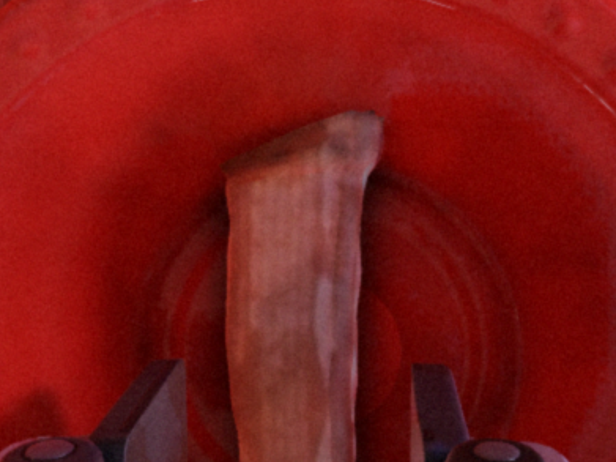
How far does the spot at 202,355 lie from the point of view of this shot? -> 17.8 centimeters
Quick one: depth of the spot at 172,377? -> 14.3 centimeters
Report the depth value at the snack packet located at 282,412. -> 16.5 centimeters
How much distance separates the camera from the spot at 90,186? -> 15.5 centimeters
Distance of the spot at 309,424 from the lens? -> 16.5 centimeters
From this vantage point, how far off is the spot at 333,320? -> 16.3 centimeters
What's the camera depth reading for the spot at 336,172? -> 15.8 centimeters
